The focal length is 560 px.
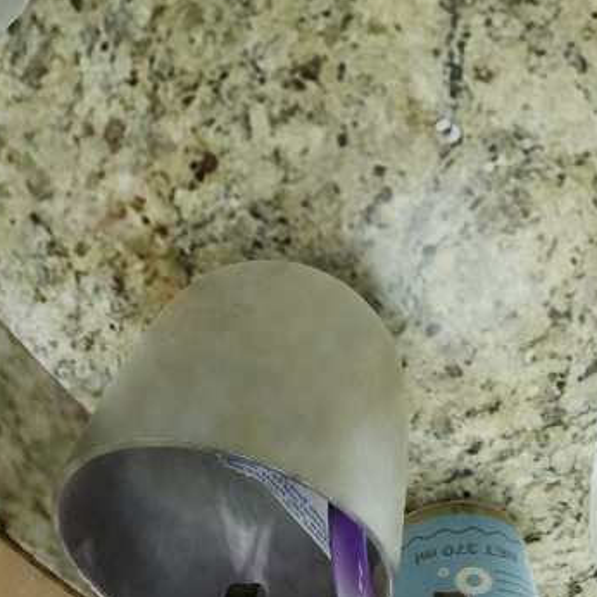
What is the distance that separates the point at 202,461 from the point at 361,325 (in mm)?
84

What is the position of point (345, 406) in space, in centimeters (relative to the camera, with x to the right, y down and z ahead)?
(1.0, 2.4, 12.2)

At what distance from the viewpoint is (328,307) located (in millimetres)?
152

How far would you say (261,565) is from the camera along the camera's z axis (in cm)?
16.3

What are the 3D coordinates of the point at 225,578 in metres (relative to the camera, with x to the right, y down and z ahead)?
(-0.025, 0.085, 0.157)

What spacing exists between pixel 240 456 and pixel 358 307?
75 millimetres

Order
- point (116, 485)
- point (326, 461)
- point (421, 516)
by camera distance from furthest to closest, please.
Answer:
point (421, 516)
point (116, 485)
point (326, 461)

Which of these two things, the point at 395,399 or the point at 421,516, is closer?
the point at 395,399

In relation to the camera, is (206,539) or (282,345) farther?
(206,539)

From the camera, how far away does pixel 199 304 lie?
14.8 centimetres

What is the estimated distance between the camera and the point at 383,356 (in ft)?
0.51

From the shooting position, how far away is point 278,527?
0.586 ft

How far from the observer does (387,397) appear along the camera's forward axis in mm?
141

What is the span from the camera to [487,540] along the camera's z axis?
0.685 ft

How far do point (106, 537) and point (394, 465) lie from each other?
8.0cm

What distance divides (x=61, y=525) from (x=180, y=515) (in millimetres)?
57

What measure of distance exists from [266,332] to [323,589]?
0.08 meters

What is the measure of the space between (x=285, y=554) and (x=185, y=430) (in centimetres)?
8.6

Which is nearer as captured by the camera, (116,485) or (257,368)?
(257,368)

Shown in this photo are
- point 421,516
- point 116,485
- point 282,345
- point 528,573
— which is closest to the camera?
point 282,345

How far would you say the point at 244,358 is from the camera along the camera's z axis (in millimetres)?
123

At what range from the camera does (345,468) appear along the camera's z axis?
108 millimetres

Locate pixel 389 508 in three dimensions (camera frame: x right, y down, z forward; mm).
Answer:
(18, 45, 114)
